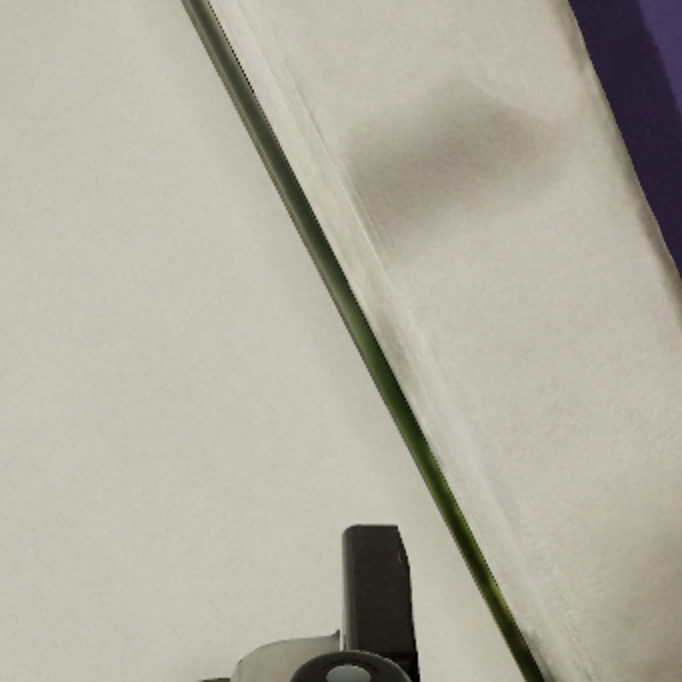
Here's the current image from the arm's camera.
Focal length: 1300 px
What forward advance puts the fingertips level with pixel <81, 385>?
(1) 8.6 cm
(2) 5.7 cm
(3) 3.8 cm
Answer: 2
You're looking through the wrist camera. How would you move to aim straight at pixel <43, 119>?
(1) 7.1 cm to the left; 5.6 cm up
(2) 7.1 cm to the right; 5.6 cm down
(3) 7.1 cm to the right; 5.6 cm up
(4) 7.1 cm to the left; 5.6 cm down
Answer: 1
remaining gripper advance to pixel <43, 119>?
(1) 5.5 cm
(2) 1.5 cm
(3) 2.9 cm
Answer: 1
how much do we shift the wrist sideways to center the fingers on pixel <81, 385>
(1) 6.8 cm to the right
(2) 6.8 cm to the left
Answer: 2
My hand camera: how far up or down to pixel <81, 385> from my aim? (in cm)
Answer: 1.3 cm up
